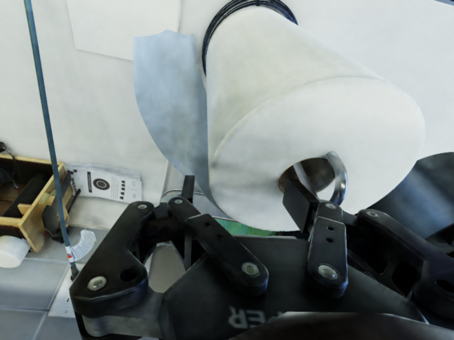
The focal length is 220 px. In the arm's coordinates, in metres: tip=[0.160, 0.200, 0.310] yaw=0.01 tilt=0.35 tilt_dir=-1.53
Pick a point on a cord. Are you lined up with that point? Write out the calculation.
Cord: pixel (60, 208)
Spot straight below the gripper: (219, 65)
Gap right in the picture: about -0.292 m
Gap up in the picture: about -0.220 m
Picture right, in the arm's axes = (cos(yaw), sin(yaw)) = (cos(0.01), sin(0.01)) = (1.000, 0.010)
Picture up, in the arm's axes = (-sin(yaw), cos(yaw)) = (-0.010, 1.000)
Move = gap right * picture right + gap up * picture up = -0.292 * (1.000, 0.010) + (-0.220) * (-0.010, 1.000) = (-0.290, -0.223) m
Goal = tip + move = (0.160, 0.200) + (-0.290, -0.223) = (-0.130, -0.023) m
Length of the move = sqrt((-0.290)^2 + (-0.223)^2) = 0.366 m
Lined up (within 0.02 m)? 0.366 >= 0.02, so no
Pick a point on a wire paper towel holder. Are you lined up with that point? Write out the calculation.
Wire paper towel holder: pixel (289, 15)
Spot straight below the gripper: (219, 65)
Gap right in the picture: about 0.100 m
Gap up in the picture: about 0.073 m
Picture right, in the arm's axes = (cos(yaw), sin(yaw)) = (cos(0.01), sin(0.01)) = (1.000, 0.010)
Picture up, in the arm's axes = (-sin(yaw), cos(yaw)) = (-0.010, 1.000)
Move = gap right * picture right + gap up * picture up = 0.100 * (1.000, 0.010) + 0.073 * (-0.010, 1.000) = (0.099, 0.074) m
Goal = tip + move = (0.160, 0.200) + (0.099, 0.074) = (0.259, 0.274) m
Length of the move = sqrt(0.099^2 + 0.074^2) = 0.124 m
Lined up (within 0.02 m)? 0.124 >= 0.02, so no
